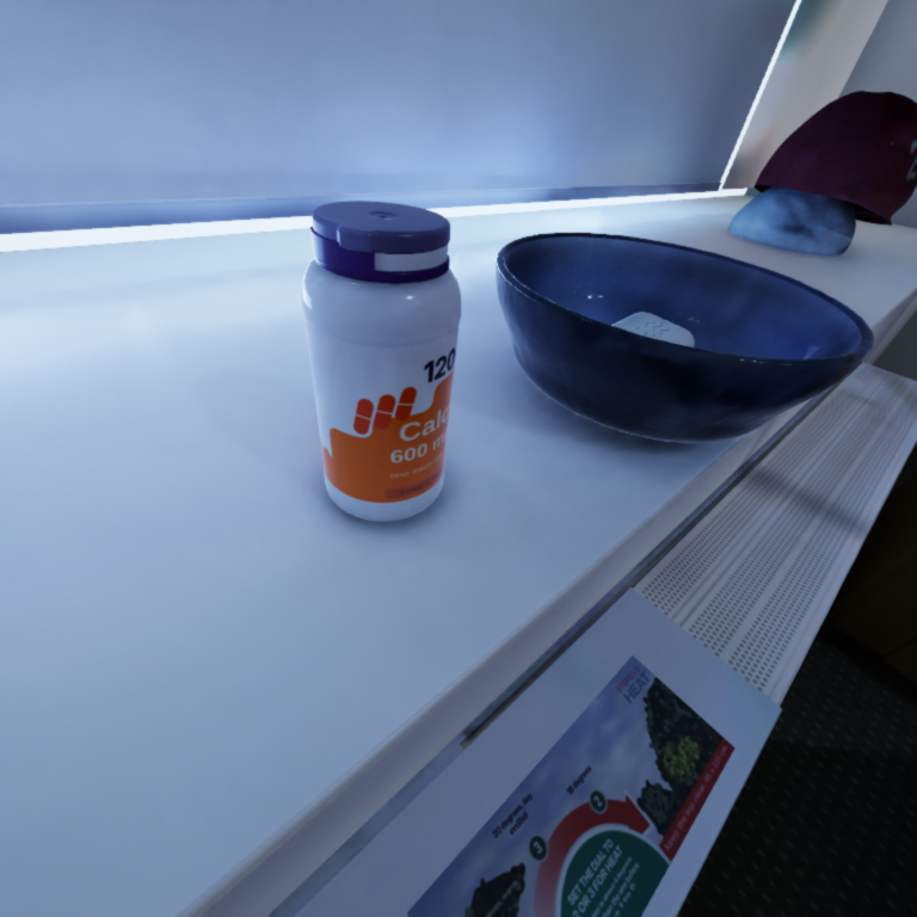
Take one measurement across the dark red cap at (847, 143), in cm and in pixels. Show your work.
Real span ≈ 15.2 cm
Opposite edges: (832, 196), (863, 90)
Span in the image = √((863 - 832)² + (196 - 90)²) = 110 px
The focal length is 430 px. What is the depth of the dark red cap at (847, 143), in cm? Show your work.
Depth = focal length · real span / span in the image = 430 · 15.2 / 110 = 59.4 cm
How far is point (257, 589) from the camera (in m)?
0.145
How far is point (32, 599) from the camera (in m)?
0.134
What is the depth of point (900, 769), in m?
0.831
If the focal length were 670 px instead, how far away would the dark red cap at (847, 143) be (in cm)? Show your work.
Depth = focal length · real span / span in the image = 670 · 15.2 / 110 = 92.6 cm
